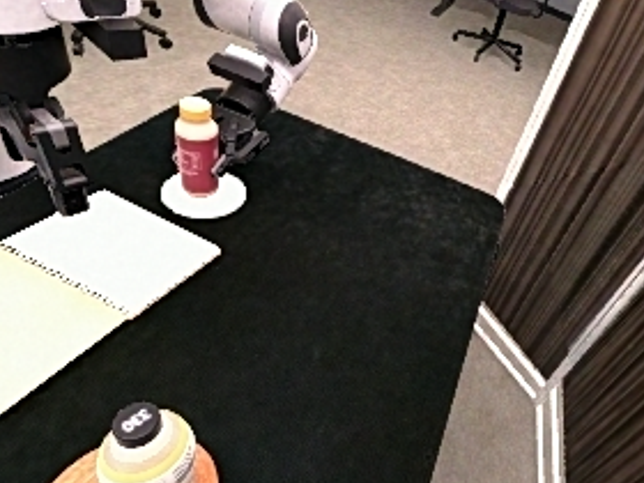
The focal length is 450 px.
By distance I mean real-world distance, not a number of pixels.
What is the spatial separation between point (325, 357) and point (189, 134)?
1.250 feet

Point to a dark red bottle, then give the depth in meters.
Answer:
(196, 132), 0.770 meters

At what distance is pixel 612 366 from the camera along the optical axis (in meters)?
0.964

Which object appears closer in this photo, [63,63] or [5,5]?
[5,5]

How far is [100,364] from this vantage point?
68.7 cm

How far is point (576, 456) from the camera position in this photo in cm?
104.5

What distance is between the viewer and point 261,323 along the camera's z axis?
73.2 cm

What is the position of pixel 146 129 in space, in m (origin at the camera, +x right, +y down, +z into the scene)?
(-0.288, -0.215, 1.026)

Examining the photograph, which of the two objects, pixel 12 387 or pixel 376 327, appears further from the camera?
pixel 376 327

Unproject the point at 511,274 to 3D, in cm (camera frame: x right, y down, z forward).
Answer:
(61.3, 11.0, 134.5)

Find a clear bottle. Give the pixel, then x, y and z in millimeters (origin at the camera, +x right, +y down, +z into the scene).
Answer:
[134, 474], at (-127, 183, 444)

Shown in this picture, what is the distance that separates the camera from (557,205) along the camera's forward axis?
110.0 centimetres

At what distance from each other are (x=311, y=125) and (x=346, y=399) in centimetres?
66.2

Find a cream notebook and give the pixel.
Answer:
(35, 325)

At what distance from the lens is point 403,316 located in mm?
746

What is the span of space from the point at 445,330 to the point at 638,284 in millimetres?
582

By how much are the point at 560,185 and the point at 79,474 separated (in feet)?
3.454

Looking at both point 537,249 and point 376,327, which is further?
point 537,249

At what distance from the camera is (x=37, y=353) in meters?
0.685

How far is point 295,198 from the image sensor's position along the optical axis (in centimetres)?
92.4
